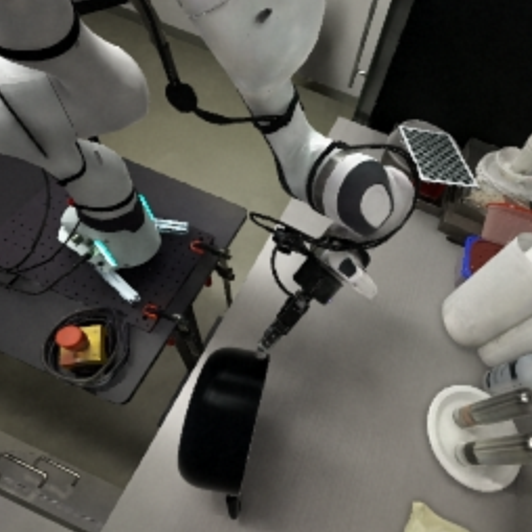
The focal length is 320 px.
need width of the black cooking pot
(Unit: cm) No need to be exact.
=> 10 centimetres
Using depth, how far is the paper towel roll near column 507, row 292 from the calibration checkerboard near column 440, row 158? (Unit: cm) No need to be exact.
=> 59 centimetres
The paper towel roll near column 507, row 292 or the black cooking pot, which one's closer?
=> the black cooking pot
